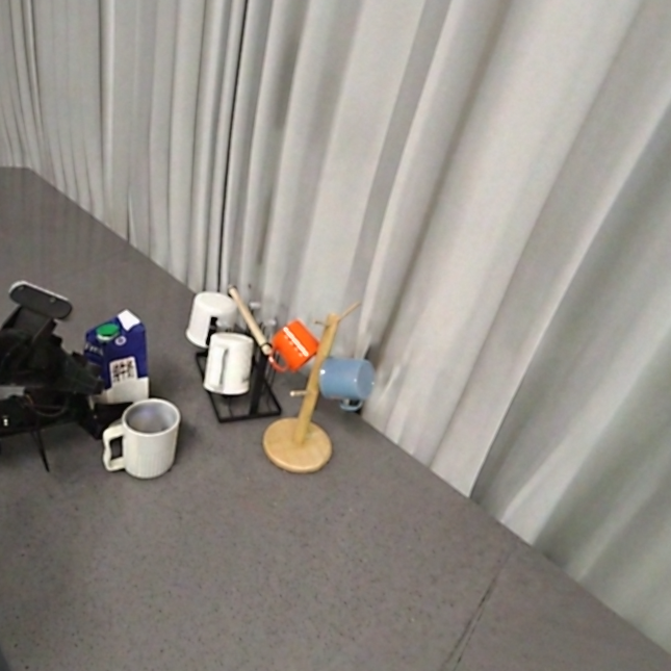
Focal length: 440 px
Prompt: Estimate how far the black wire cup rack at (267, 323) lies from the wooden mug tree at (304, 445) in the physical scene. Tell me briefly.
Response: My estimate is 25.6 cm.

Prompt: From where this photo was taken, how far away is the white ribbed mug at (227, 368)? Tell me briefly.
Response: It's roughly 78.3 cm from the lens.

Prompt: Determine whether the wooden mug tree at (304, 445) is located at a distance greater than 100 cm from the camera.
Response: no

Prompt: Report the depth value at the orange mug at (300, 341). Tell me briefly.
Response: It's about 73.3 cm away.

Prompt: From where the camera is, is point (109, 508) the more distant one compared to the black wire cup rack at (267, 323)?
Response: no

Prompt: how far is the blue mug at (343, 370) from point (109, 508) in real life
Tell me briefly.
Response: Estimated: 39.9 cm.

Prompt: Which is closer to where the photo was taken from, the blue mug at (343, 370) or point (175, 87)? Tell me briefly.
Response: The blue mug at (343, 370).

